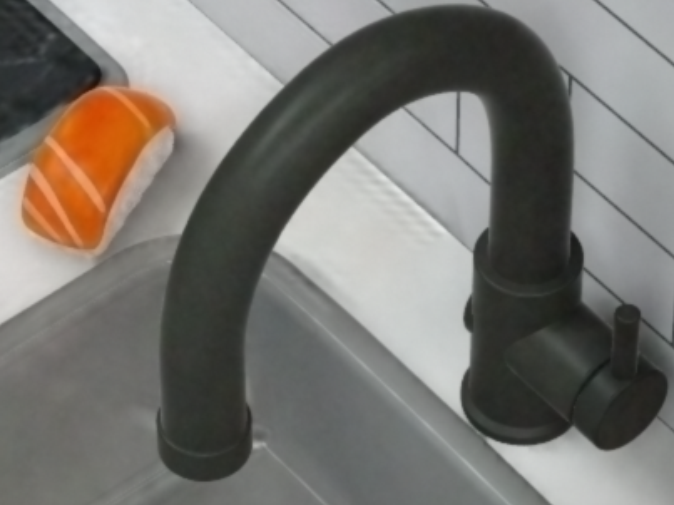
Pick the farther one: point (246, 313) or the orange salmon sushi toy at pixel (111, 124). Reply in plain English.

It's the orange salmon sushi toy at pixel (111, 124).

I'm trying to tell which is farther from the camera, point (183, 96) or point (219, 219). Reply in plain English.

Point (183, 96) is further.

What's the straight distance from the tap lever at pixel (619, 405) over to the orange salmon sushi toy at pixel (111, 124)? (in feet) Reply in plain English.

About 0.6 ft apart.

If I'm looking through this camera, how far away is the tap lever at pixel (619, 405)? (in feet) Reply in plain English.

4.2 ft or so.

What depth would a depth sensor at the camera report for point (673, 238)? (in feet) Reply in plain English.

Its depth is about 4.2 ft.

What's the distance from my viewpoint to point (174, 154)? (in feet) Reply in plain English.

Its depth is about 4.6 ft.

